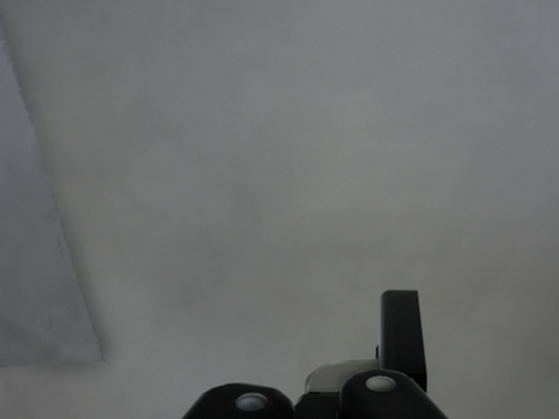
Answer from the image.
Prompt: Where does the point at (289, 238) sit laterally compared with the fingertips (m)? A rough figure will do.
Response: 0.07 left

Prompt: In this picture, the point at (159, 8) is left of the gripper or right?
Response: left

Prompt: Measure how far the point at (477, 107) sits above or below the gripper's centerline in the wrist view. Answer in m. A rough figure will do.
Response: 0.02 up

